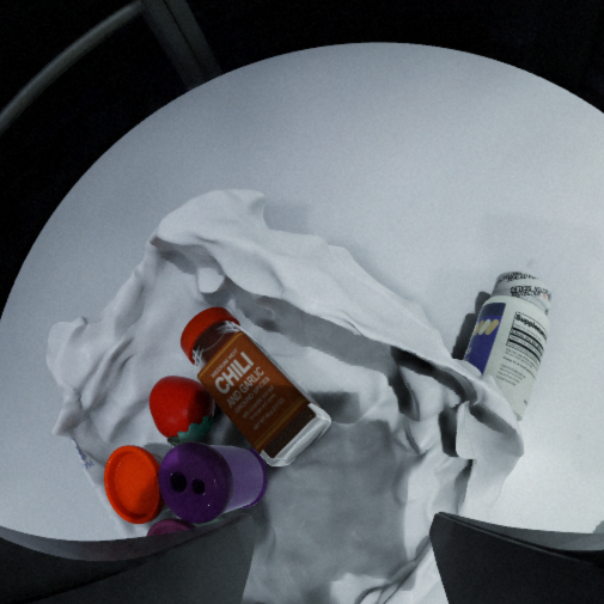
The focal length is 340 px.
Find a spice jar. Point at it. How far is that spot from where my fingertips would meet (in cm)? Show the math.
Where the fingertips would meet: at (343, 526), depth ≈ 9.9 cm
Spice jar: at (297, 425), depth ≈ 17.7 cm
Ahead = object depth − fingertip depth = 17.7 − 9.9 = 7.8 cm
Right of the fingertips ≈ -2.3 cm
Down from the fingertips ≈ -1.6 cm
Total distance = √(ahead² + right² + down²) = √(7.8² + (-2.3)² + (-1.6)²) = 8.3 cm
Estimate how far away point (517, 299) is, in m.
0.17
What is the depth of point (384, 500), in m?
0.18
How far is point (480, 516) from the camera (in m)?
0.15
